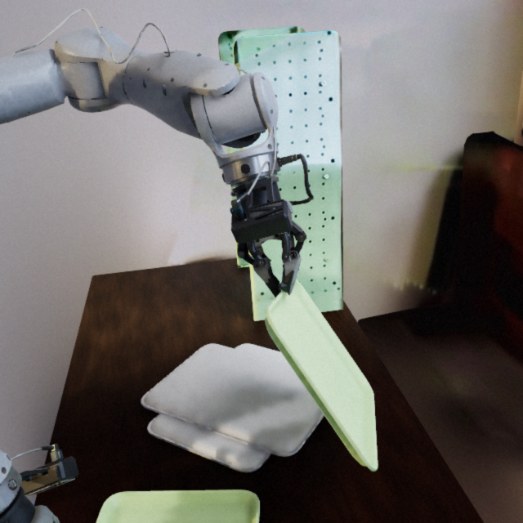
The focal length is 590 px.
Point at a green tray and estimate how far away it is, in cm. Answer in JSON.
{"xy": [288, 328], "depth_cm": 74.5}
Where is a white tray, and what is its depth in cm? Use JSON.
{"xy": [184, 440], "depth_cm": 93.1}
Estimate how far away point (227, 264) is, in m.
1.576
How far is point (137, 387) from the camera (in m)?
1.087
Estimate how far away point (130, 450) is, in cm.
93.3
